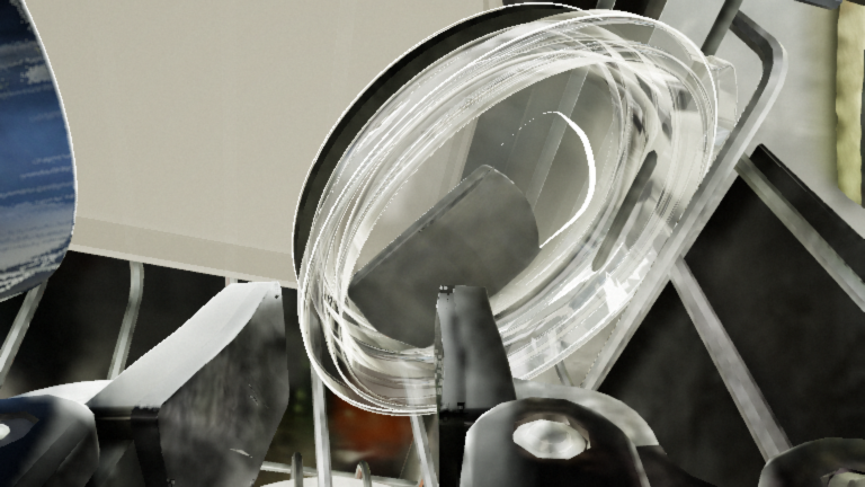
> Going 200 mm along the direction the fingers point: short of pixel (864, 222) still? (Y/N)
N
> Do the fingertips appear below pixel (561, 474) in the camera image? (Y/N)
N
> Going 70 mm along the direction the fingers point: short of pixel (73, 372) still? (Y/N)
Y
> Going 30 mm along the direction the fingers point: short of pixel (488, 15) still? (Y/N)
N
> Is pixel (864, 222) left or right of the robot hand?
Right
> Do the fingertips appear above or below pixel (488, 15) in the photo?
Below
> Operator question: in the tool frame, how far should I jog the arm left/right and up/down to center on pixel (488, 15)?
0.020 m right and 0.050 m up
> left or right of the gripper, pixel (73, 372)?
Left
